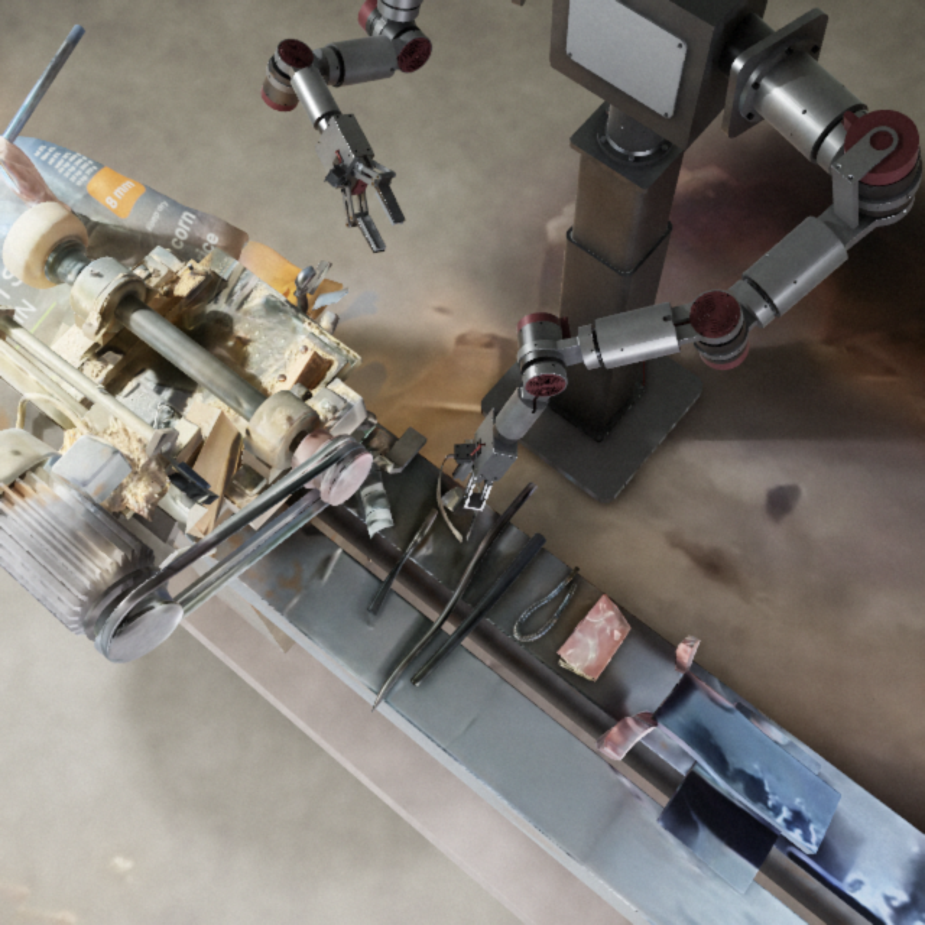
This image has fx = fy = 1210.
Input: longest dimension the reddish rectangular slab at pixel (588, 661)
Give it in cm. Spell it out.
Output: twelve centimetres
Input: Give your best guess for how wide the reddish rectangular slab at pixel (588, 661) is. Give it in cm. Spell it out.
Output: seven centimetres
Input: dist the silvery grey roll at pixel (369, 496) to the reddish rectangular slab at pixel (588, 661)? Give it in cm. Spell it out.
Output: forty-five centimetres
Input: Where along the depth axis is the reddish rectangular slab at pixel (588, 661), counting from the camera? Give it in cm. Spell it out.
Output: one hundred ninety-two centimetres
Input: Along the viewing direction, how far away is the long bent rod at pixel (405, 661)? Give it in cm. Spell it out.
Output: one hundred ninety-three centimetres
